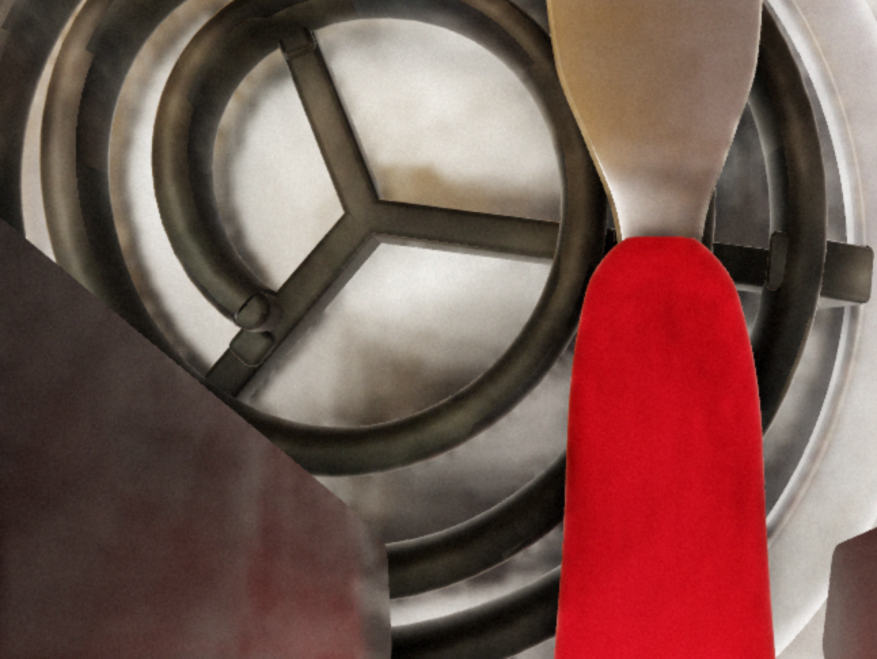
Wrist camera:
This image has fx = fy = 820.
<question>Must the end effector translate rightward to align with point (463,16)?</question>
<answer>no</answer>
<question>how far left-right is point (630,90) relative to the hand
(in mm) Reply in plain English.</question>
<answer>It comes to 3 millimeters right.</answer>
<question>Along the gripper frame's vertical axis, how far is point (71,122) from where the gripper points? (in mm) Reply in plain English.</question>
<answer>39 millimeters up in the tool frame.</answer>
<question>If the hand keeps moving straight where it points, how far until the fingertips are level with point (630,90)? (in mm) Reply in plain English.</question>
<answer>Around 22 millimeters to go.</answer>
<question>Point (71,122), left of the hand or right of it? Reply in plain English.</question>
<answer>Easy: left.</answer>
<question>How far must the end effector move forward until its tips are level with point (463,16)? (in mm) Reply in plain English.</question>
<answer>Something like 32 millimeters.</answer>
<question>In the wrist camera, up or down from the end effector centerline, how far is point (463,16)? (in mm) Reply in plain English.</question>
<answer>51 millimeters up.</answer>
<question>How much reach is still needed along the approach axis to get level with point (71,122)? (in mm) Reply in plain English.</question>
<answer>Approximately 27 millimeters.</answer>
